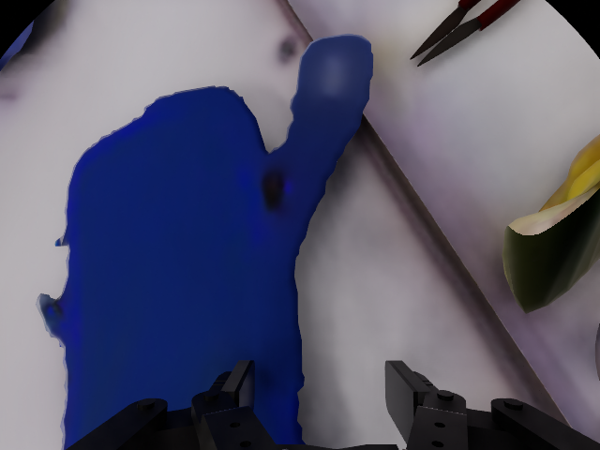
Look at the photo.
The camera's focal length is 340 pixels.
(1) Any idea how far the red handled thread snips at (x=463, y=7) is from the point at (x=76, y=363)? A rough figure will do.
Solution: Roughly 32 centimetres
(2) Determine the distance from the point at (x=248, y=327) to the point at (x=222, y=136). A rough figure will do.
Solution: Roughly 10 centimetres
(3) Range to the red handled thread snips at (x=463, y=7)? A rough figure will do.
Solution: Roughly 19 centimetres
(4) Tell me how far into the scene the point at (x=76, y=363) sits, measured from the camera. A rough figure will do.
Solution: Roughly 22 centimetres
